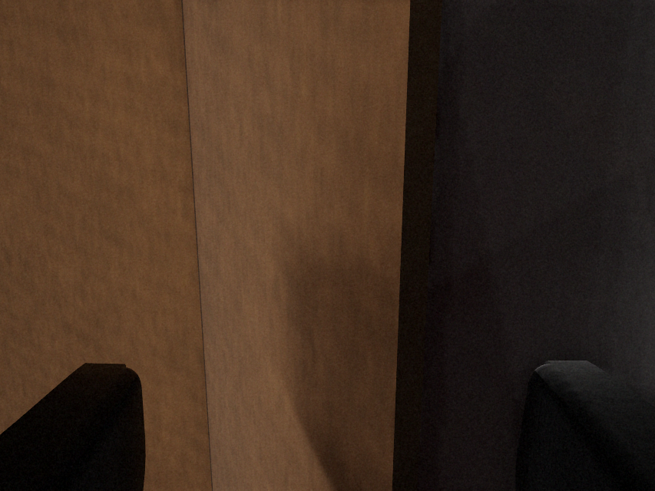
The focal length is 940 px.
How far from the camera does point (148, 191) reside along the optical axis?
15.4 cm

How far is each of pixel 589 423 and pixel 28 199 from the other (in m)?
0.135

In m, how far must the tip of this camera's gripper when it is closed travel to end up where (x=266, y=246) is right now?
0.026

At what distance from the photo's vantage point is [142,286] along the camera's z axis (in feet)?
0.538

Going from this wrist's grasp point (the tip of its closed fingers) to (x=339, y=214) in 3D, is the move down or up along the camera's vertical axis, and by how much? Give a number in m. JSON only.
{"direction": "up", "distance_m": 0.023}

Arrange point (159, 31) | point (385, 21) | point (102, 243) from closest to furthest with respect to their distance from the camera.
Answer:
point (385, 21)
point (159, 31)
point (102, 243)

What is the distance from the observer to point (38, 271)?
0.188 m

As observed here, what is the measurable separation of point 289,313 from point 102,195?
6.9 centimetres

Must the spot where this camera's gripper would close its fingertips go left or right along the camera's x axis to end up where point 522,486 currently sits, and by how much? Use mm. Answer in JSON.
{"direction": "right", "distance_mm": 18}

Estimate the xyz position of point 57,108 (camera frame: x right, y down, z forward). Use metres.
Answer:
(-0.047, -0.024, 0.164)

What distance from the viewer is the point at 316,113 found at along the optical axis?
0.087 metres

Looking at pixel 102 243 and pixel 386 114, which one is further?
pixel 102 243

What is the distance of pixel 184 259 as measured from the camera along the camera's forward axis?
6.03 inches

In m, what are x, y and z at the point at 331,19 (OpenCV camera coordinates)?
(0.000, -0.019, 0.080)

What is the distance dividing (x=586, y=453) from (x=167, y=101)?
92 mm

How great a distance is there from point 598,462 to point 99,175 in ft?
0.372

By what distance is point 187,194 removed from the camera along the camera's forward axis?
14.7cm

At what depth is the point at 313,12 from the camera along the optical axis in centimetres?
8.4

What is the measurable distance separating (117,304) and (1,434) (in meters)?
0.100

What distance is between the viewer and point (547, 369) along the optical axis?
0.086 meters

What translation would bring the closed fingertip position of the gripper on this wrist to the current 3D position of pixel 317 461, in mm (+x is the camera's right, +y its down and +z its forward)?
(-2, 4, 8)

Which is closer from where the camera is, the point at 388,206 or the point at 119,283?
the point at 388,206

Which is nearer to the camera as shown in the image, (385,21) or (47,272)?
(385,21)

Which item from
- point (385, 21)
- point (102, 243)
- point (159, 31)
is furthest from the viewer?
point (102, 243)

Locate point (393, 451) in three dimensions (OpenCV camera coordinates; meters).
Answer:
(0.006, 0.018, 0.082)

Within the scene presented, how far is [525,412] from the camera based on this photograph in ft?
0.298
